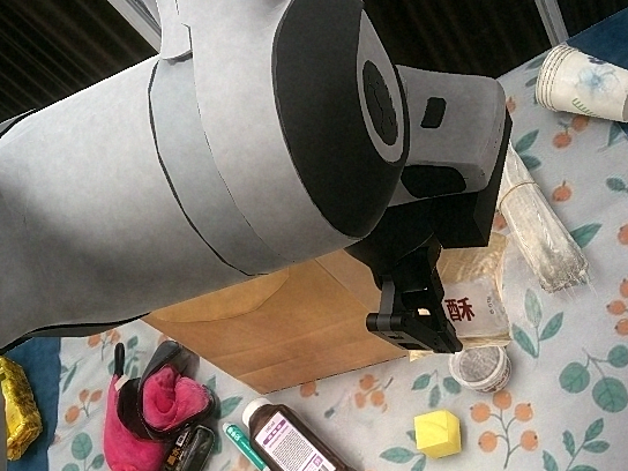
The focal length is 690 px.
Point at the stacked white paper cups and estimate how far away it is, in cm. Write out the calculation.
Location: (592, 92)
Edge pixels: (581, 114), (599, 60)
Size in pixels = sqrt((599 - 581)**2 + (114 - 60)**2) = 57 px
Physical size ~ 6.1 cm
Depth = focal length * physical size / size in pixels = 690 * 6.1 / 57 = 73.8 cm
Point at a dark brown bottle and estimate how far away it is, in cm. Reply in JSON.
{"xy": [290, 442], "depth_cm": 75.0}
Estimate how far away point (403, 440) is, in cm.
73.0
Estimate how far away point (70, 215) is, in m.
0.25
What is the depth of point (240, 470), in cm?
81.6
